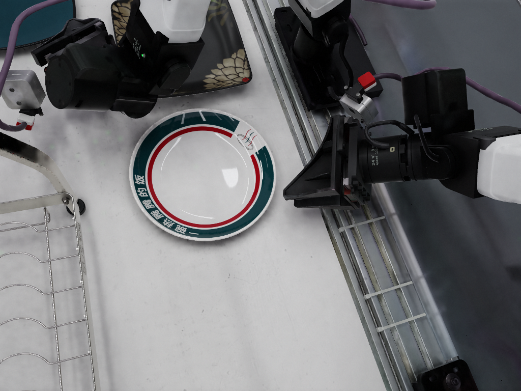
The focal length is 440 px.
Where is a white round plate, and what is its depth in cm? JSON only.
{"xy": [203, 155], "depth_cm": 65.4}
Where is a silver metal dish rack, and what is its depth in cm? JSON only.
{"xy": [16, 150], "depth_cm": 43.3}
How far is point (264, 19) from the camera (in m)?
0.78
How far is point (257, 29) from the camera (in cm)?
79.1
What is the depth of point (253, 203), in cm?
62.9
